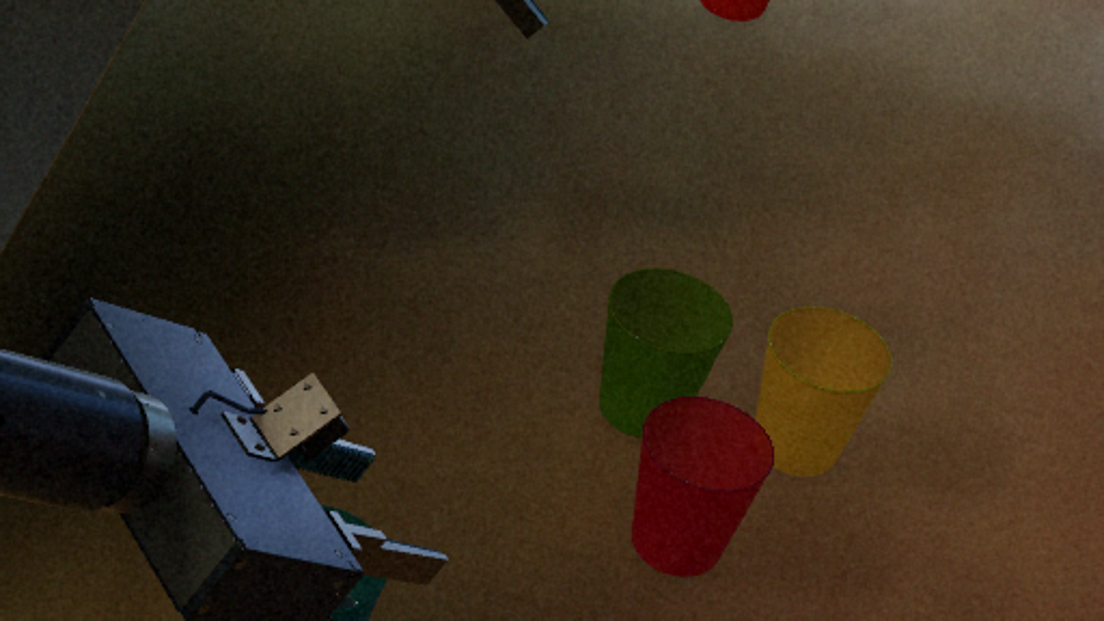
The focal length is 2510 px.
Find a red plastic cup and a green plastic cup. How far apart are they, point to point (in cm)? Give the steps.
Red plastic cup: pixel (704, 477), depth ≈ 143.6 cm
Green plastic cup: pixel (671, 326), depth ≈ 151.0 cm
Gap in the image plane ≈ 8.7 cm
Depth gap = 151.0 − 143.6 = 7.4 cm
Total distance = √(gap in the image plane² + depth gap²) = √(8.7² + 7.4²) = 11.4 cm
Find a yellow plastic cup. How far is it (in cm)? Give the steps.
Position in the image: (844, 376)
Edges: (763, 361), (861, 420)
Apparent size = √((861 − 763)² + (420 − 361)²) = 114 px
Actual size ≈ 6.7 cm
Distance from the camera = focal length × actual size ÷ apparent size = 2510 × 6.7 ÷ 114 = 147.5 cm
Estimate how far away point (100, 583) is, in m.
1.327
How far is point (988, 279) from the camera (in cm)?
168.8
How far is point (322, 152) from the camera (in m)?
1.648
